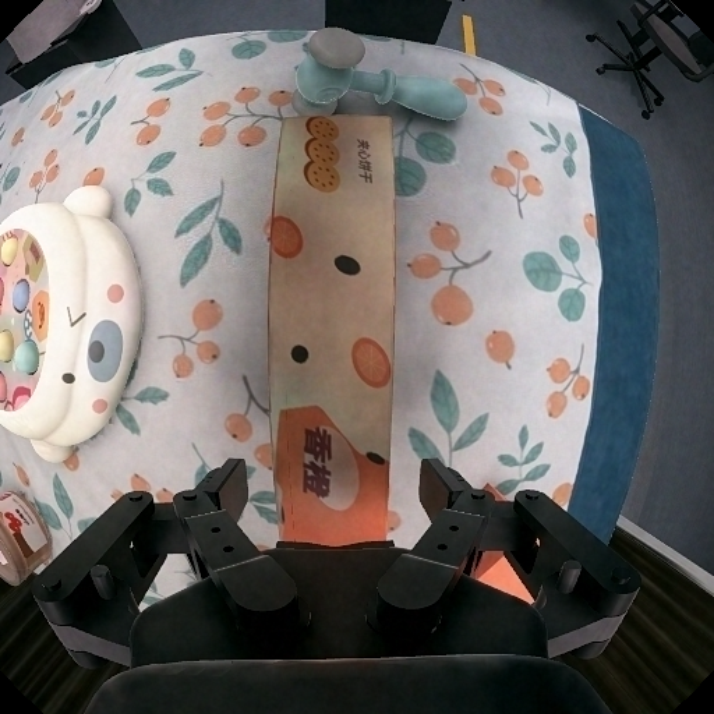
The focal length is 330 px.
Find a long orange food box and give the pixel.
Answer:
(314, 212)

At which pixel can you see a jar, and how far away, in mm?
(36, 538), 172 mm

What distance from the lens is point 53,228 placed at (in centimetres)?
14.3

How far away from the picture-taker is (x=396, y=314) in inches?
8.17

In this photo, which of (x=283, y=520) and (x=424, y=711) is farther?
(x=283, y=520)

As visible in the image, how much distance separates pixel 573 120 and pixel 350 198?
28.7cm

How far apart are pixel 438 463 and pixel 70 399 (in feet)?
0.75

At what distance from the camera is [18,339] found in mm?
141

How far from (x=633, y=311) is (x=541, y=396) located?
141mm

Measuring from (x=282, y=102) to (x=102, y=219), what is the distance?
160 mm

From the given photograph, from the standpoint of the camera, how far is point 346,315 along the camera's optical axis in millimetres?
123

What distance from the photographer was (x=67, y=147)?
0.576 feet

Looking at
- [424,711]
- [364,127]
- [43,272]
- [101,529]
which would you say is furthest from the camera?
[43,272]

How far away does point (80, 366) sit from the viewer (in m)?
0.16

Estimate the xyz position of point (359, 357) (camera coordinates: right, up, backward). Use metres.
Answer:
(0.001, 0.000, -0.124)

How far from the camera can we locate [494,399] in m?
0.22

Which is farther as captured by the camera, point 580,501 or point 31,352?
point 580,501

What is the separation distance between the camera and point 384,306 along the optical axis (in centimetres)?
12.4

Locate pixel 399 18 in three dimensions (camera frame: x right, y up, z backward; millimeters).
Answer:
(50, 398, -235)

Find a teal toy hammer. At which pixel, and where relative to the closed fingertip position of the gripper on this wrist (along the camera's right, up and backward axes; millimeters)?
(346, 50), offset (5, 225, 17)
